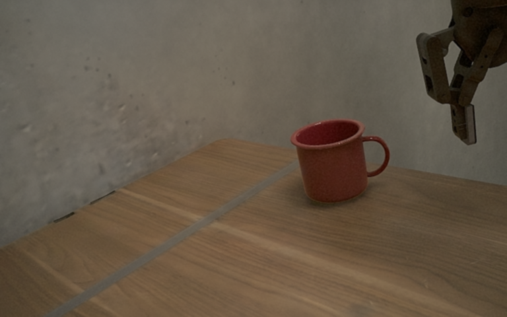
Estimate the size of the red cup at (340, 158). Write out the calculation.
Actual size ≈ 10.9 cm
Edges: (300, 170), (387, 145)
Size in the image = √((387 - 300)² + (170 - 145)²) = 91 px
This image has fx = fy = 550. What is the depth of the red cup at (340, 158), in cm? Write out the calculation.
Depth = focal length × actual size / size in the image = 550 × 10.9 / 91 = 65.9 cm
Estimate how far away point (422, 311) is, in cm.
46.4
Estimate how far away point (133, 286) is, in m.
0.59
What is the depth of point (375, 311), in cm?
47.6
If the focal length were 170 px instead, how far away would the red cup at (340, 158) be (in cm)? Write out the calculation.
Depth = focal length × actual size / size in the image = 170 × 10.9 / 91 = 20.4 cm
